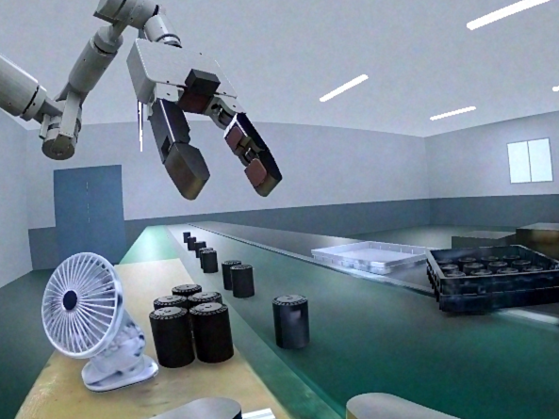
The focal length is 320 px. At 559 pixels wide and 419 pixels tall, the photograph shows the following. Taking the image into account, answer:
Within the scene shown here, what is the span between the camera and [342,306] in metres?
0.698

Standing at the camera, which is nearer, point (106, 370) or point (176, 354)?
point (106, 370)

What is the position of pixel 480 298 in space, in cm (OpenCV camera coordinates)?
(39.0, 17.2, 51.5)

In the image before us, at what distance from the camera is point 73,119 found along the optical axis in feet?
1.937

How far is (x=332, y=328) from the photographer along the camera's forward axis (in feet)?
1.890

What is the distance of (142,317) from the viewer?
0.652 meters

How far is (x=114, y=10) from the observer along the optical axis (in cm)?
44.7

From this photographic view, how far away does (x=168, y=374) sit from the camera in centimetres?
40.1

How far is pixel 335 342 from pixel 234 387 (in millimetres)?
213

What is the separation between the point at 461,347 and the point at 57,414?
1.915 ft

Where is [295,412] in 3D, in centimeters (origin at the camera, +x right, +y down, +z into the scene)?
(1.5, 22.8, 30.5)

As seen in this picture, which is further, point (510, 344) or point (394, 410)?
point (510, 344)

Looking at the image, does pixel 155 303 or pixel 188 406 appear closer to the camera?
pixel 188 406

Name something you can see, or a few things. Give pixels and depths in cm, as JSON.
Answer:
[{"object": "white tray", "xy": [363, 256], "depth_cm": 121.5}, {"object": "white desk fan", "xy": [75, 315], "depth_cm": 33.0}]

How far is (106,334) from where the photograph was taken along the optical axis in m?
0.327

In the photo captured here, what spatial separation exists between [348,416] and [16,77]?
0.748 m

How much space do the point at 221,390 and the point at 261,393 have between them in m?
0.053

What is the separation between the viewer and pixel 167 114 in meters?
0.338
